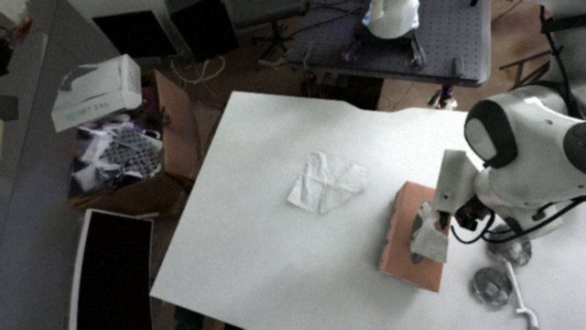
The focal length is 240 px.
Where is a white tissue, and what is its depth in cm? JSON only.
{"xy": [316, 184], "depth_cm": 78.1}
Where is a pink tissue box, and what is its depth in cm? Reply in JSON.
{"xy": [429, 277], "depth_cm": 52.7}
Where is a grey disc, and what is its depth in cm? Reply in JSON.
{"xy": [498, 288], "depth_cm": 58.8}
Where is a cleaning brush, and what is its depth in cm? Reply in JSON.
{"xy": [518, 248], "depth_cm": 58.1}
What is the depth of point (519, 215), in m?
0.383
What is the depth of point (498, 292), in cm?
58.5
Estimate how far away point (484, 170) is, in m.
0.423
